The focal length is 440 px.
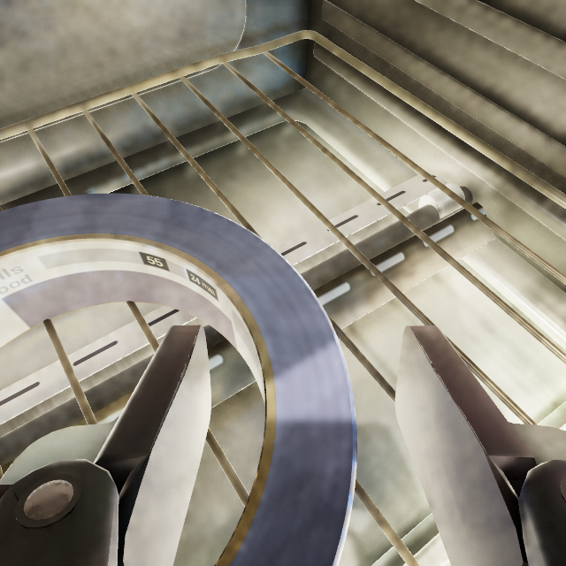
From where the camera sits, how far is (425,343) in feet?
0.252

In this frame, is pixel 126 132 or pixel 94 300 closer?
pixel 94 300

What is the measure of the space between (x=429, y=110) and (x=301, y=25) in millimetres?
93

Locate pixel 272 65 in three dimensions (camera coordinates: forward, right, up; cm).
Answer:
(22.2, -0.5, 11.1)

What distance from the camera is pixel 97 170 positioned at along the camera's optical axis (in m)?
0.203

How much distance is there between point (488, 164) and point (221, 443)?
13.4cm

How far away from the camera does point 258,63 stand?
0.711ft

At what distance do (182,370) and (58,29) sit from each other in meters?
0.149

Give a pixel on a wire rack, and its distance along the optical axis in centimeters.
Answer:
(69, 111), 16.2 centimeters

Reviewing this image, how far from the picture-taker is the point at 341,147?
0.704ft

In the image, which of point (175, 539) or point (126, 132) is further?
point (126, 132)

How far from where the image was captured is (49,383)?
0.438ft

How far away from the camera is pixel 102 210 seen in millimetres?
102

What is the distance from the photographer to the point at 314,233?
6.74 inches

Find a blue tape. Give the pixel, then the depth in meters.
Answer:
[75, 256], 0.100 meters

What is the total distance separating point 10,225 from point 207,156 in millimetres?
133

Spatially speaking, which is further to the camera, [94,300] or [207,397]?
[94,300]

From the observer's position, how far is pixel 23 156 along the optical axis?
0.184 meters

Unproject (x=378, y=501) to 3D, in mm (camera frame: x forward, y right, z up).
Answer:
(129, 28, -65)
